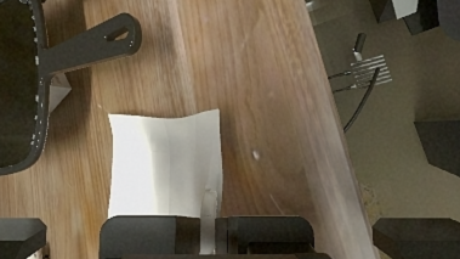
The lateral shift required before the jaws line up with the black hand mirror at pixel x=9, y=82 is 19.9 centimeters to the left.
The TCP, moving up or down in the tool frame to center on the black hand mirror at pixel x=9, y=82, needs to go 10.5 centimeters up.
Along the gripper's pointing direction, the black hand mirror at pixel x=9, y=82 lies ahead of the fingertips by 8.0 centimeters.
